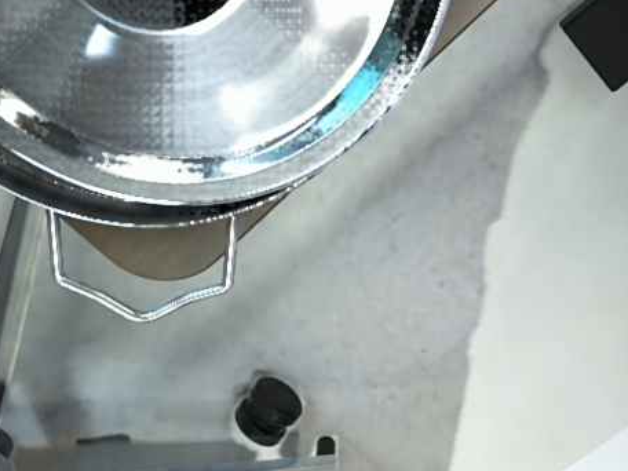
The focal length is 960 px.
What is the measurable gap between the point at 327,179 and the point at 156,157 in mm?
797

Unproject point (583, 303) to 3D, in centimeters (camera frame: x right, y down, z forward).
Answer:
(28.8, 7.2, 101.1)

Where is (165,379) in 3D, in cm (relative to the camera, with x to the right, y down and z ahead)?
(-16.4, 16.0, 107.8)

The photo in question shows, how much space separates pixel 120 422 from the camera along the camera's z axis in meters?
1.11

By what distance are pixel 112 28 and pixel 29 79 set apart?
0.02 m

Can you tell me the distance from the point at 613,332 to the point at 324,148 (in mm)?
923

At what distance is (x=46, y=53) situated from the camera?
0.550 ft

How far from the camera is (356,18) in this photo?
16.0cm

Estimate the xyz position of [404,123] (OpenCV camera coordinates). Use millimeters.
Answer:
(88, -109, 941)

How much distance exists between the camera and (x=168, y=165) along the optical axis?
0.17 m

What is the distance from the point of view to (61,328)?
105.8cm

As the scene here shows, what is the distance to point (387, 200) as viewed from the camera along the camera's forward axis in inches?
38.40

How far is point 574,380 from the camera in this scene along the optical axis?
3.451 ft

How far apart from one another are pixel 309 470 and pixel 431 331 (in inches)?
7.79

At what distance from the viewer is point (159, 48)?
0.16m

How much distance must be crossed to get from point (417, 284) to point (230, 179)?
0.85 m

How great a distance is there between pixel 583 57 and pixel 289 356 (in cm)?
43.9

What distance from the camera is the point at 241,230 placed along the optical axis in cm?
21.3
